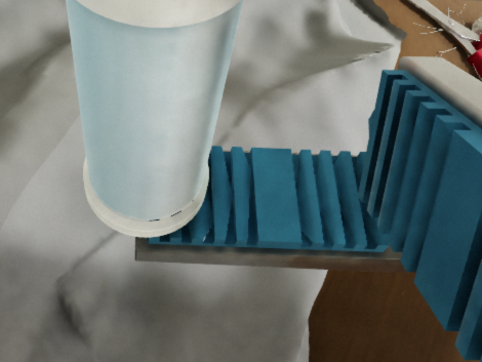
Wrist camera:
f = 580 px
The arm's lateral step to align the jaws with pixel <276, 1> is 6.5 centimetres to the right.
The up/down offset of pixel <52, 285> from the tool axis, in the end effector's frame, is 8.5 centimetres down.
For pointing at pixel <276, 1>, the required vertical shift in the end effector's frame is down.
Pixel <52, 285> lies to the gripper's left.
